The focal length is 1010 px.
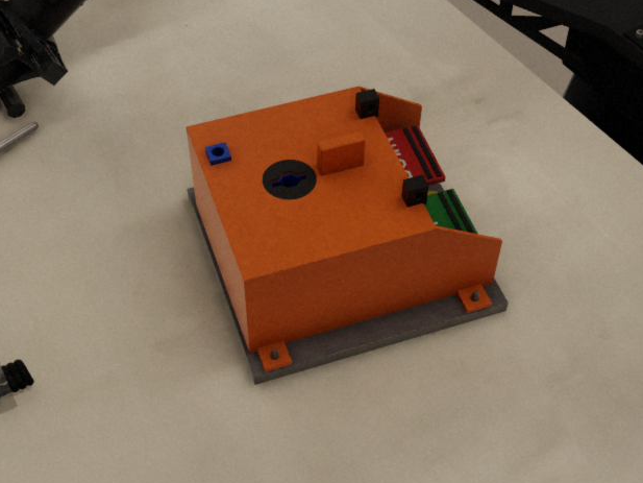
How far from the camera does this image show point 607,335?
82.1cm

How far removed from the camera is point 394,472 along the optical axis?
0.744 metres

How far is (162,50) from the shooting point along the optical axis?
103.6cm

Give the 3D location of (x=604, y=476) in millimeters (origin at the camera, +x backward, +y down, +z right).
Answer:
(-743, 171, 207)

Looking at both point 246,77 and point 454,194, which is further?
point 246,77

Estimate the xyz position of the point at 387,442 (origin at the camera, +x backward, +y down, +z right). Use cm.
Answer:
(-75.8, 15.0, 4.9)

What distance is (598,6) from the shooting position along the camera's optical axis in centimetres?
105.6

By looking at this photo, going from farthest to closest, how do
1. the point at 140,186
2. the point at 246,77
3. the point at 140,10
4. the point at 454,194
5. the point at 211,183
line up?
the point at 140,10, the point at 246,77, the point at 140,186, the point at 454,194, the point at 211,183

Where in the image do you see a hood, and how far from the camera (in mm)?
[359, 185], 776 mm

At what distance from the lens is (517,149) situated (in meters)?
0.951

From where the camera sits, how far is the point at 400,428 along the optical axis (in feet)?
2.514

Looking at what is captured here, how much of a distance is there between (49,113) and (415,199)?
16.13 inches

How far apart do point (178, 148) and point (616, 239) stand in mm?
405

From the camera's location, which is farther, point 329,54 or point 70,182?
point 329,54

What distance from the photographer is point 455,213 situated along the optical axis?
2.690ft

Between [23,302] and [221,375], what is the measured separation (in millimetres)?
182

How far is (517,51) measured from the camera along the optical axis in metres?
2.179

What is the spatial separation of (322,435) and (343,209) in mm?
171
